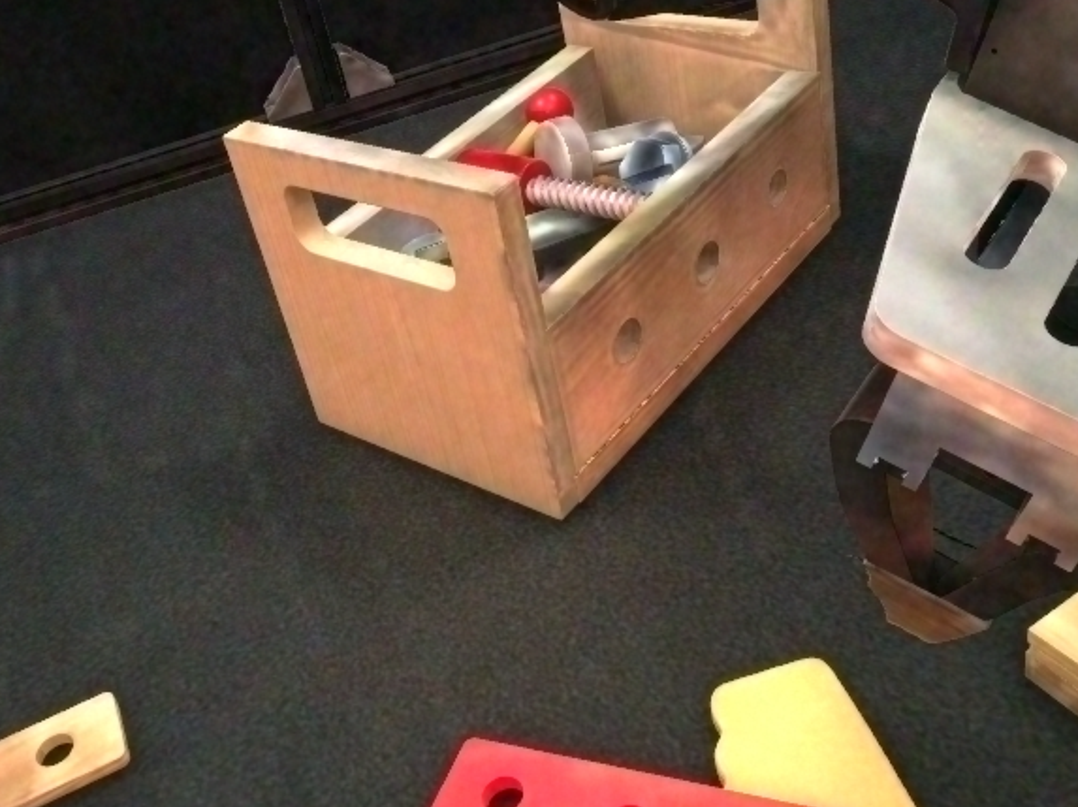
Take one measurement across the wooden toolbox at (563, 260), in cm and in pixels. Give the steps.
True size ≈ 23.1 cm
Endpoints: (295, 352), (836, 167)
Size in the image = √((836 − 295)² + (352 − 167)²) = 572 px
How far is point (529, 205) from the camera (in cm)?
49.3
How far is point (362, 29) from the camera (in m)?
0.716
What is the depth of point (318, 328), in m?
0.465
